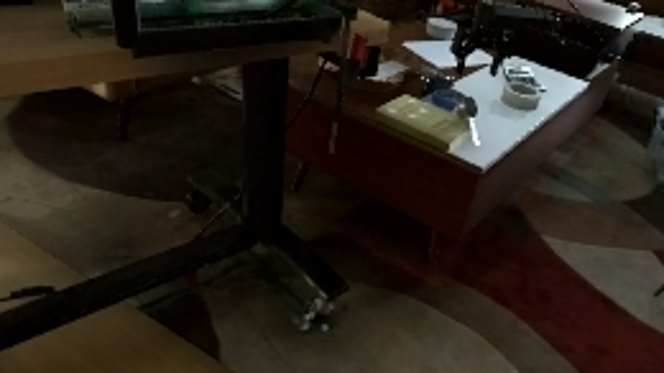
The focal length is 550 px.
1. What's the z-distance of the yellow paperback book located at (x=443, y=129) from the camera?
1.29 m.
2. closer one? the point at (x=662, y=297) / the point at (x=266, y=103)
The point at (x=266, y=103).
3. Range to the point at (x=514, y=233)?
1.73 m.
4. Tell me the distance between the yellow paperback book located at (x=443, y=129) and the point at (x=266, y=103).
0.40 m.
